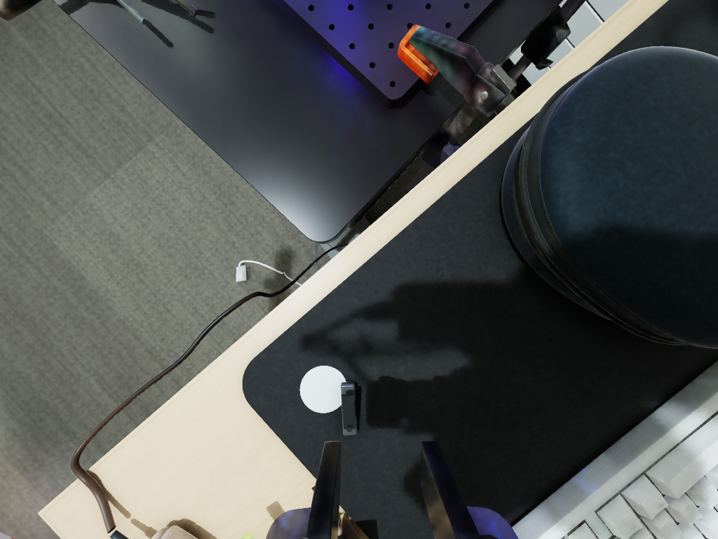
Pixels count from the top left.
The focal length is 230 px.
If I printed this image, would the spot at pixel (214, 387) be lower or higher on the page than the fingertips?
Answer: higher
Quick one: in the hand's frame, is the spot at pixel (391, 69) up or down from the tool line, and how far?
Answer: up: 0.269 meters
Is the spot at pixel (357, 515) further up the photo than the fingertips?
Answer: no
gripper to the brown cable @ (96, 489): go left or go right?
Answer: left
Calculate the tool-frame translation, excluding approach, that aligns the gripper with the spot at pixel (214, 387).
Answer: left: 0.127 meters, down: 0.010 meters
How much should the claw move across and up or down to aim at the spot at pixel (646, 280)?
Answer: right: 0.149 meters, up: 0.079 meters
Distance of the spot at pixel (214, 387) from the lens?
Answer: 0.184 meters
